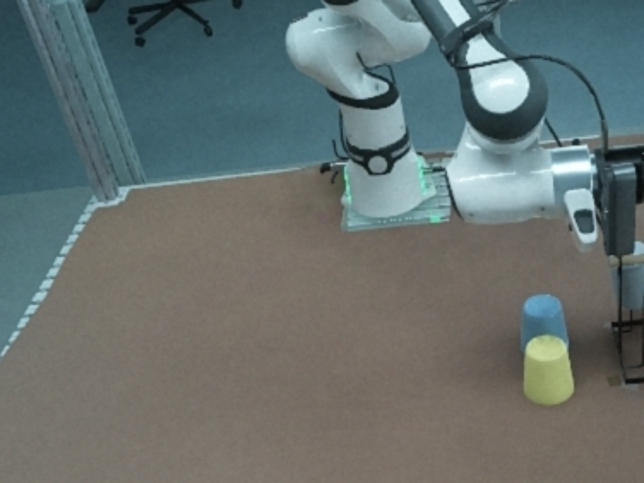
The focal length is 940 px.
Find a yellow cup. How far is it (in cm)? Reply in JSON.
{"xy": [542, 375], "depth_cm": 135.0}
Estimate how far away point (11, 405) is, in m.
1.570
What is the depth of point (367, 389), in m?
1.464
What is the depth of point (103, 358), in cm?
163.0
